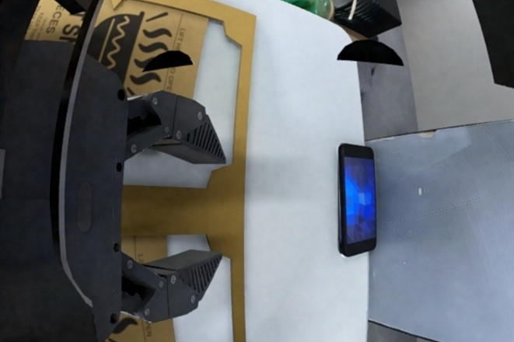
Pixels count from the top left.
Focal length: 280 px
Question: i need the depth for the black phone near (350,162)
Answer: 41.1 cm

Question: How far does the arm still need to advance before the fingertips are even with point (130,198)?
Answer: 0.9 cm

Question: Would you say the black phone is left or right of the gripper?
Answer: right

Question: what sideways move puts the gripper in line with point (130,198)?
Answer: 8.9 cm to the left

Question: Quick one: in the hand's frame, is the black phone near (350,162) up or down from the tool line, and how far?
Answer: 6.9 cm up

